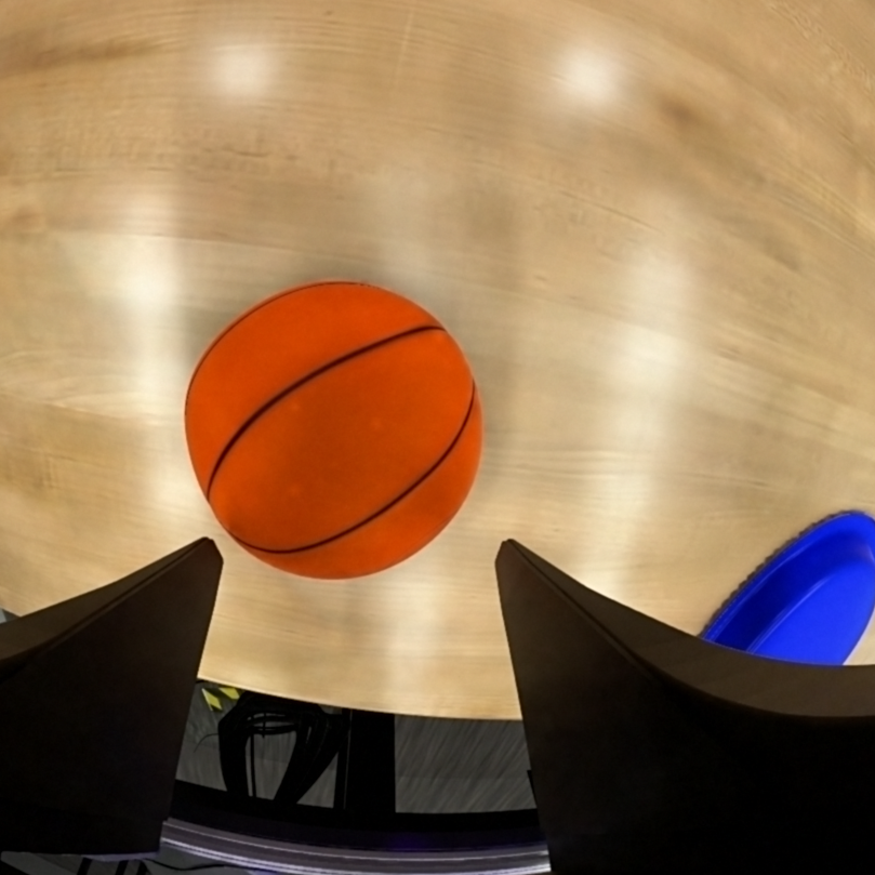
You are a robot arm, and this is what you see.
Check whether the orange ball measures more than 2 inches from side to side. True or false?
True.
